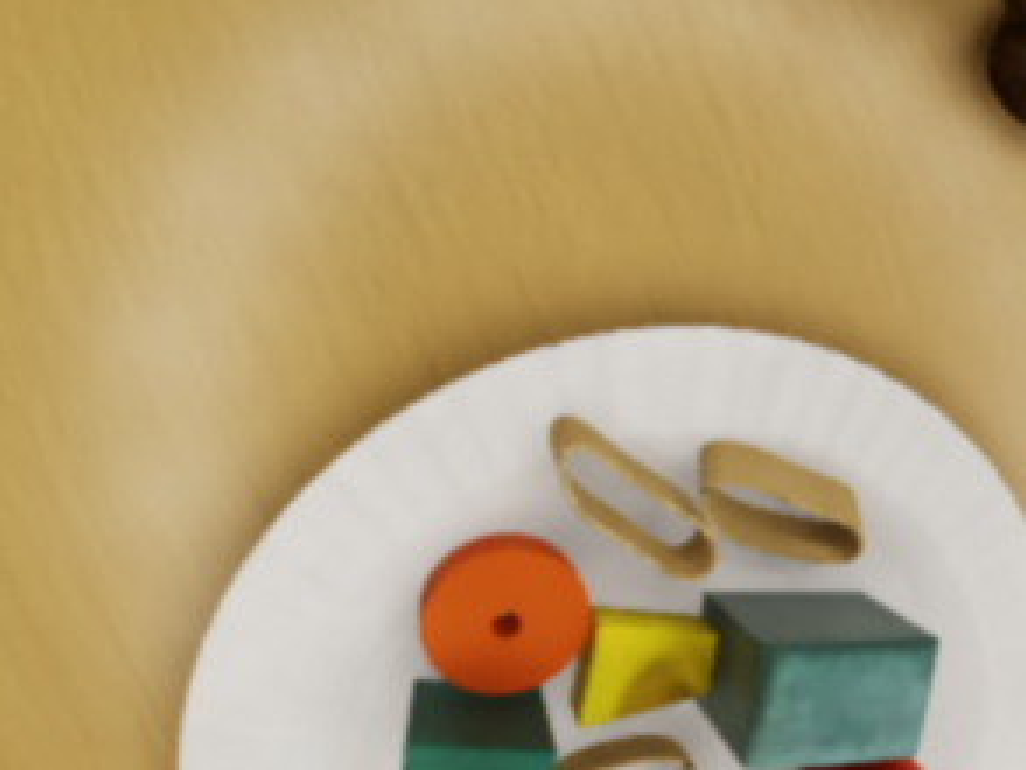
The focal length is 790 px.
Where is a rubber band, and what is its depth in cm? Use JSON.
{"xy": [779, 470], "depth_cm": 15.4}
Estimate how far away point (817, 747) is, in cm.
14.1
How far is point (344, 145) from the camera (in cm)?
15.7
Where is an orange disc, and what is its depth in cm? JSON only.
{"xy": [467, 600], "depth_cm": 15.7}
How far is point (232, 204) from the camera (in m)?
0.159
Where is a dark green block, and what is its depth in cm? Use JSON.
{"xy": [498, 768], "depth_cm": 14.3}
